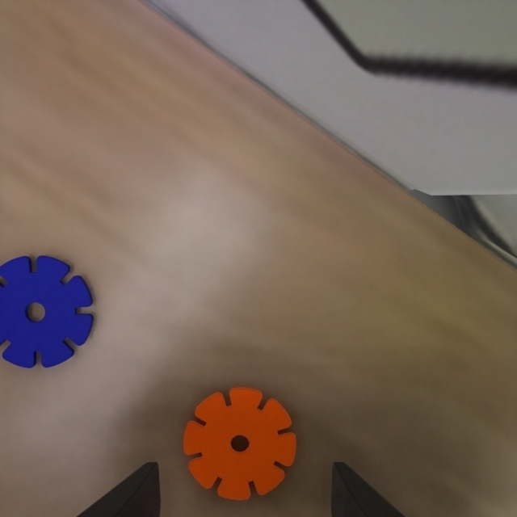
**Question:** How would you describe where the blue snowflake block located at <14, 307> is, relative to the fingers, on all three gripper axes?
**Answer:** About 6.7 cm to the left, 3.7 cm up and 2.7 cm forward.

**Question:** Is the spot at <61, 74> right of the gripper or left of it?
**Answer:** I'd say left.

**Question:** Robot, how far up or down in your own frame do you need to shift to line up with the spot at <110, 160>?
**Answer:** Nudge it 7.8 cm up.

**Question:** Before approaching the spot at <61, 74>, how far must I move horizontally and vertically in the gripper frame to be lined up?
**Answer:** In the tool frame, pointing the fingers straight at the spot at <61, 74> calls for a shift of 5.4 cm to the left and 10.2 cm up.

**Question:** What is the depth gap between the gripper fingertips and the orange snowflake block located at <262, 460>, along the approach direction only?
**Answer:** 1.8 cm.

